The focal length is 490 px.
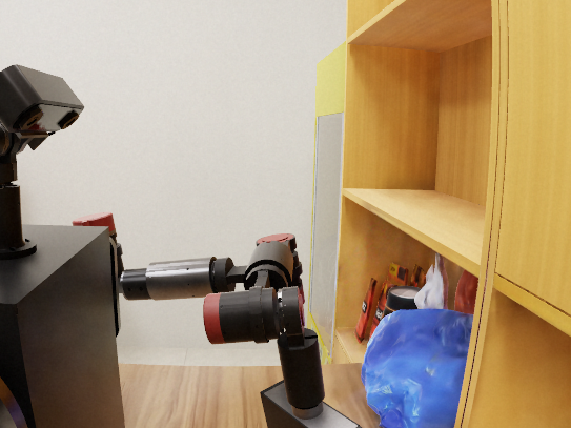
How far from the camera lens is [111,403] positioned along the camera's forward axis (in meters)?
0.580

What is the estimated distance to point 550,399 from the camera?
0.615 meters

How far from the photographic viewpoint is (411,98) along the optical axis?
142.2cm

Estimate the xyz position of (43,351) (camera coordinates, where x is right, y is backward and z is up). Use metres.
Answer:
(-0.198, -0.361, -0.114)

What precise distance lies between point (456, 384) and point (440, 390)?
0.037m

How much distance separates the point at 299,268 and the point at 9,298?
0.498 meters

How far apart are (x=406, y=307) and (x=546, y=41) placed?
2.837ft

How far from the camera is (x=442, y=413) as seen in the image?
849 mm

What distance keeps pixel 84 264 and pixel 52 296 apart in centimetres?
10.3

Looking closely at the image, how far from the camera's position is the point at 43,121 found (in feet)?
1.376

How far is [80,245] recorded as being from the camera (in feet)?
1.619

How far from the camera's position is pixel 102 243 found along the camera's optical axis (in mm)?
564

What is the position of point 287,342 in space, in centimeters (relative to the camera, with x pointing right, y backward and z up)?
(0.2, -50.9, -13.5)

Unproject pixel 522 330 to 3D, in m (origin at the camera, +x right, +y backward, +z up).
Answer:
(0.311, -0.587, -0.155)

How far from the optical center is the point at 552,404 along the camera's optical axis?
617 millimetres

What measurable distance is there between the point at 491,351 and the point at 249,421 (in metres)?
0.519

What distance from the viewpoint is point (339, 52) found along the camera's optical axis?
4.980 feet
